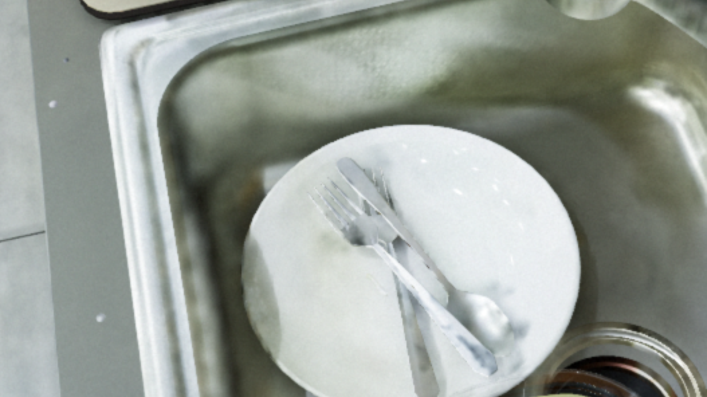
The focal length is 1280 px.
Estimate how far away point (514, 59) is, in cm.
88.0
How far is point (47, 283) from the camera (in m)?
1.764
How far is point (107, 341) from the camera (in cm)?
72.2
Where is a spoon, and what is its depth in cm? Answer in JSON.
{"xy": [491, 321], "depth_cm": 83.1}
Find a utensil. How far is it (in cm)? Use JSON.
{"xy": [423, 385], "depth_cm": 79.1}
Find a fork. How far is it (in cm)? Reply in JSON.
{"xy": [368, 232], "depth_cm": 85.9}
